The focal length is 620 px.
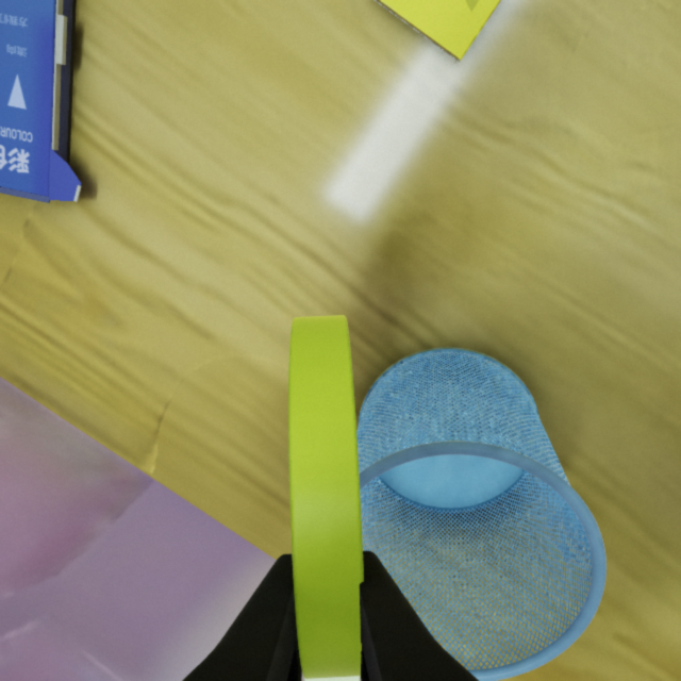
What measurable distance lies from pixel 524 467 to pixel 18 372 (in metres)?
0.25

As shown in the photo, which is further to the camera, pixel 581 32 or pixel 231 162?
pixel 231 162

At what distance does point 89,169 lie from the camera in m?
0.28

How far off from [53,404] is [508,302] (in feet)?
0.75

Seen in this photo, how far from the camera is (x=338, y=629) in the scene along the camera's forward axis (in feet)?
0.31

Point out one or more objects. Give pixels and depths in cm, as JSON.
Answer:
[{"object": "green tape roll", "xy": [329, 398], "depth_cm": 9.8}, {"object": "blue pencil cup", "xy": [462, 444], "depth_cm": 18.4}]

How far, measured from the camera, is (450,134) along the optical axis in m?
0.25

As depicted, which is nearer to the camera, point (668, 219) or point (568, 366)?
point (668, 219)

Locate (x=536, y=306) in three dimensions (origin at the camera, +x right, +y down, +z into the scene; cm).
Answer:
(8.5, -1.5, 27.0)

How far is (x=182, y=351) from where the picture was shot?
29.8 centimetres

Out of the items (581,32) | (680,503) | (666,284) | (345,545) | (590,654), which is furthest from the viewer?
(590,654)

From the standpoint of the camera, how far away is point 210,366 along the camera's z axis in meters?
0.30

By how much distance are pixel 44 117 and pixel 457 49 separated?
0.17 meters

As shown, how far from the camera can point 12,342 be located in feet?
1.01

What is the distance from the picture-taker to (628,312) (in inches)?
10.44

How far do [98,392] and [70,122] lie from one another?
0.417 feet

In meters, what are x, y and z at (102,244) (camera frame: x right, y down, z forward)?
(-0.110, -0.044, 0.287)

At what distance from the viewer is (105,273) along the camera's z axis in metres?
0.29
